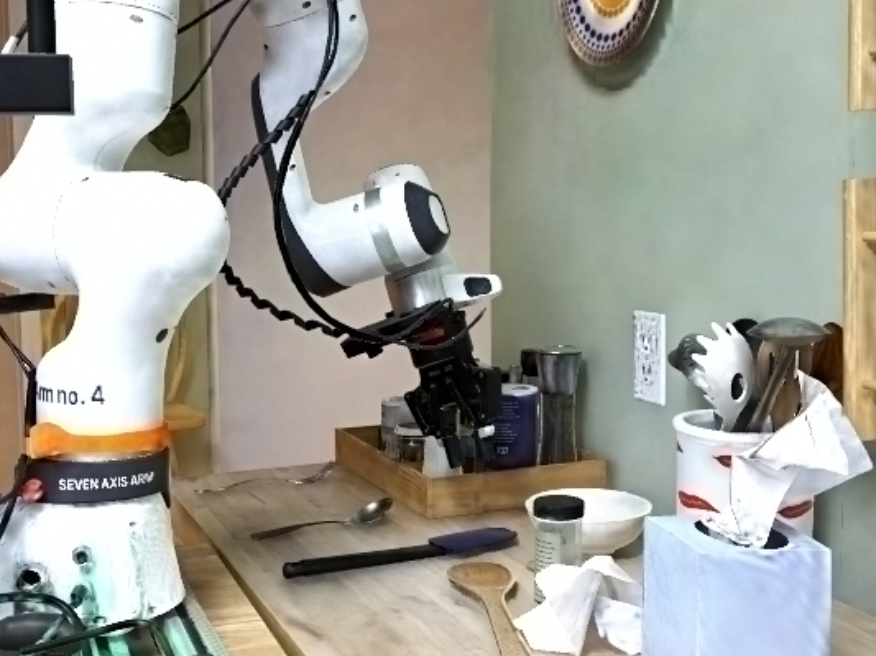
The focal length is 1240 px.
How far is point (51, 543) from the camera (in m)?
1.050
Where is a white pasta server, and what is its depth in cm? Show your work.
Location: (737, 360)
Edges: (703, 381), (754, 370)
Apparent size = sqrt((754 - 703)^2 + (381 - 370)^2) = 52 px
Physical size ≈ 4.9 cm
Depth = focal length * physical size / apparent size = 1240 * 4.9 / 52 = 116.8 cm
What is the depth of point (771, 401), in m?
1.177
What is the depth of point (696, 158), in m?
1.442
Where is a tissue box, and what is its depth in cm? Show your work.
Location: (755, 605)
Edges: (642, 618), (831, 618)
Apparent size = 831 - 642 = 189 px
Physical size ≈ 15.5 cm
Depth = focal length * physical size / apparent size = 1240 * 15.5 / 189 = 101.7 cm
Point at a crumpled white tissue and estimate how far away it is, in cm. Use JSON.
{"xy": [564, 597], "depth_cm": 106.5}
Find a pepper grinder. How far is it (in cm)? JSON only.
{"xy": [567, 359], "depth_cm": 164.6}
